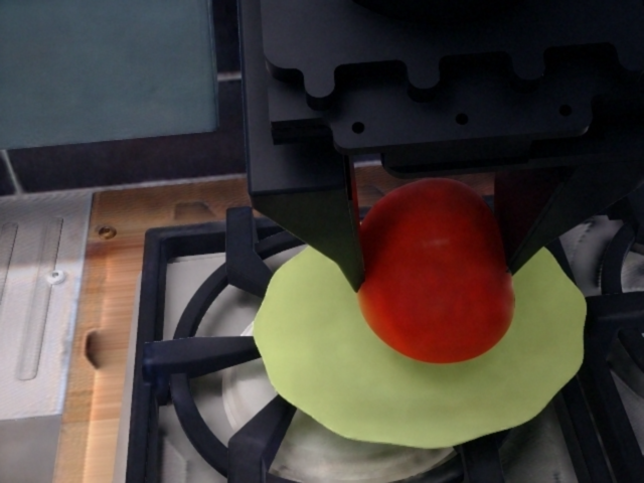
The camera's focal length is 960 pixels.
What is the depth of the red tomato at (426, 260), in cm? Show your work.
Actual size ~ 5.2 cm
Edges: (405, 184), (455, 363)
Apparent size = sqrt((455 - 405)**2 + (363 - 184)**2) = 186 px
Distance = focal length * actual size / apparent size = 960 * 5.2 / 186 = 26.8 cm
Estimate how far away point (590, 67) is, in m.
0.188
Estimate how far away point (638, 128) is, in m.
0.196
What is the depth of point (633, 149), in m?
0.194
